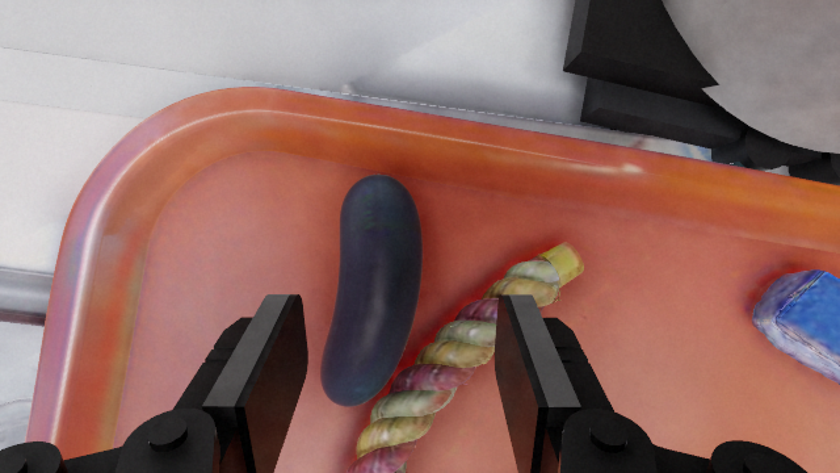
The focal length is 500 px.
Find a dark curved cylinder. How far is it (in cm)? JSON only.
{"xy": [368, 364], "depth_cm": 14.4}
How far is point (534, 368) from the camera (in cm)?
8.5
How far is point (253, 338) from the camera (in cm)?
9.3
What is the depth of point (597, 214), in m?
0.18
